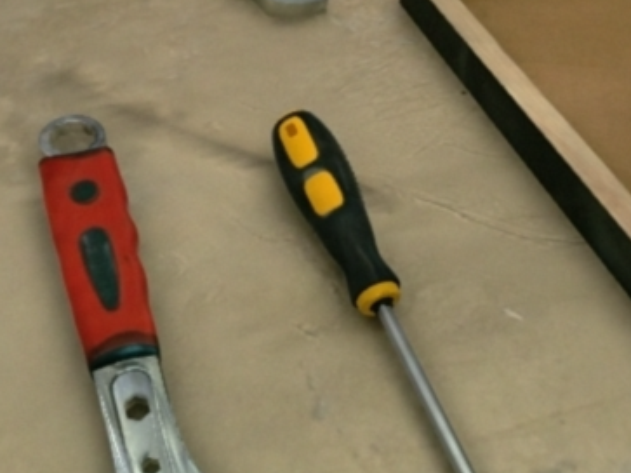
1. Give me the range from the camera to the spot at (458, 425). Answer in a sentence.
The distance from the camera to the spot at (458, 425) is 0.238 meters.
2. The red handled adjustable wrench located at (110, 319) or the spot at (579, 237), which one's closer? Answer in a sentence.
Measured from the camera, the closer of the spot at (579, 237) and the red handled adjustable wrench located at (110, 319) is the red handled adjustable wrench located at (110, 319).
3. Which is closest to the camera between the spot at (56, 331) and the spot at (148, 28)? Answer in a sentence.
In the comparison between the spot at (56, 331) and the spot at (148, 28), the closer to the camera is the spot at (56, 331).
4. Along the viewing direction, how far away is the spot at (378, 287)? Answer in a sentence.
Seen from the camera, the spot at (378, 287) lies at a depth of 0.253 meters.
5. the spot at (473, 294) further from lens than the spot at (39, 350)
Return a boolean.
true
